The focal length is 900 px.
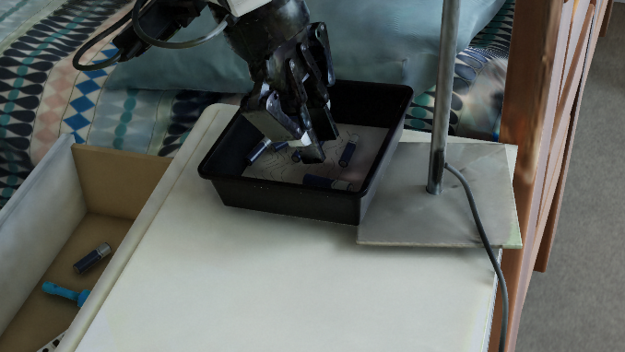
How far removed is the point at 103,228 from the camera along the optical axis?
1.115 m

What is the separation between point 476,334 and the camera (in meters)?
0.749

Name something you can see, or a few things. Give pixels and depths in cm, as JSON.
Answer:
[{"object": "small battery", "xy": [261, 146], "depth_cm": 92.1}, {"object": "large battery", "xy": [84, 263], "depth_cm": 105.2}, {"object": "table lamp cord", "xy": [495, 261], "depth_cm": 79.8}]

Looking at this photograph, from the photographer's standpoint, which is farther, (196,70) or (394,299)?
(196,70)

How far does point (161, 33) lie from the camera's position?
2.444 feet

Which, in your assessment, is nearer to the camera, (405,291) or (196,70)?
(405,291)

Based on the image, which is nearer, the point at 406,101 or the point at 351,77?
the point at 406,101

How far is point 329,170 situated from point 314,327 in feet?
0.615

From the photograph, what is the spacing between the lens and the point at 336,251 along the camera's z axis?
82.9cm

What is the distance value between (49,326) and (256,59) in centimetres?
44.5

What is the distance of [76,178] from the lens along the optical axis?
110.2cm

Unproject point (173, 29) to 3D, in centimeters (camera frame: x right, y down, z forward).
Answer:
(-11.7, -12.4, 75.8)

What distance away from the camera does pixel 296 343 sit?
748 mm

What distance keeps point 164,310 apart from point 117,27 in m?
0.247

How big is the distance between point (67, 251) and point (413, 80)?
46.5cm

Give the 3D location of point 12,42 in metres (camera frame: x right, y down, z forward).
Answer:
(-0.435, -0.193, 1.293)

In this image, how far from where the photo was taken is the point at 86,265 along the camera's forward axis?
3.455 feet

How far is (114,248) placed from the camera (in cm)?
108.8
